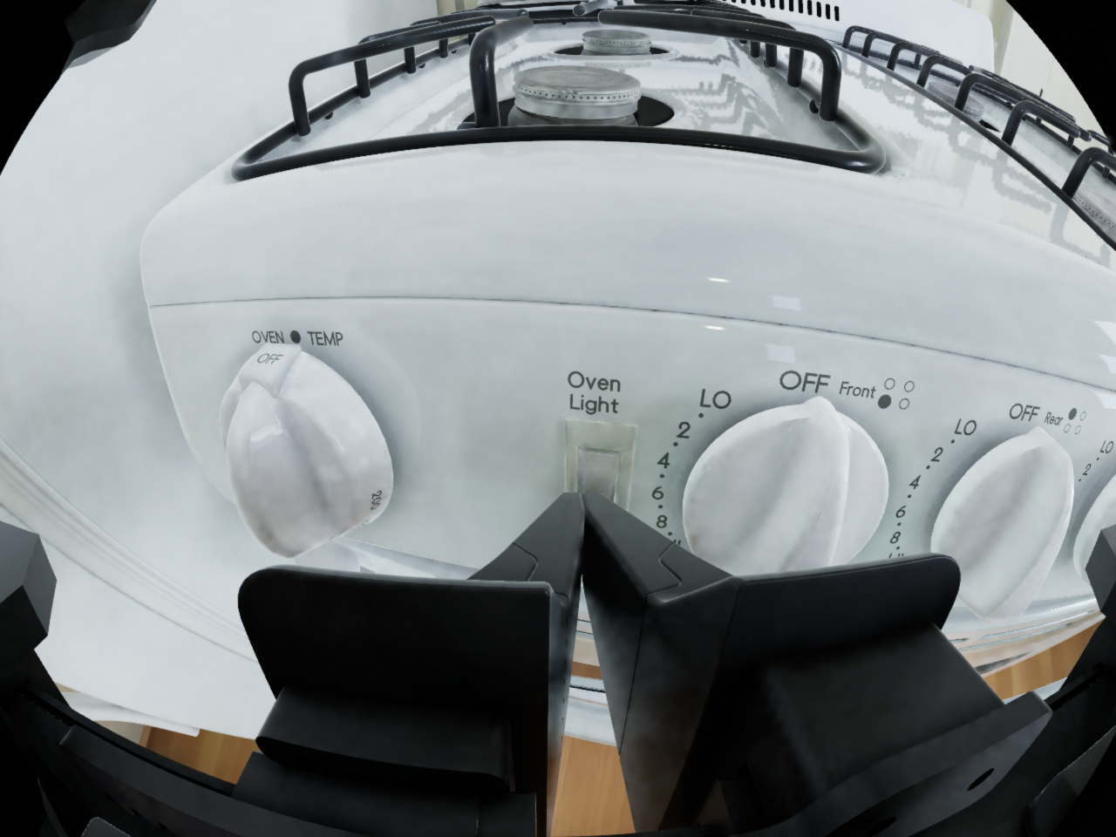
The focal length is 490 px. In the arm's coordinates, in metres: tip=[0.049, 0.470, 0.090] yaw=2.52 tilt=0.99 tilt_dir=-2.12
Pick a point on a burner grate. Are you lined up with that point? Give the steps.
Burner grate: at (455, 25)
Going straight down, the gripper lands at: (583, 576)
Offset right in the image ≈ -0.038 m
Offset up in the image ≈ 0.155 m
Image right, in the arm's axes = (cos(yaw), sin(yaw)) = (cos(2.52), sin(2.52)) = (-0.813, 0.582)
Image up, in the arm's axes = (-sin(yaw), cos(yaw)) = (-0.582, -0.813)
Move = offset right × image right + offset up × image up = -0.038 × (-0.813, 0.582) + 0.155 × (-0.582, -0.813) = (-0.059, -0.148) m
Target = tip + move = (0.049, 0.470) + (-0.059, -0.148) = (-0.010, 0.322) m
Length of the move = √((-0.059)² + (-0.148)²) = 0.159 m
Lined up (within 0.02 m)? 0.159 ≥ 0.02, so no
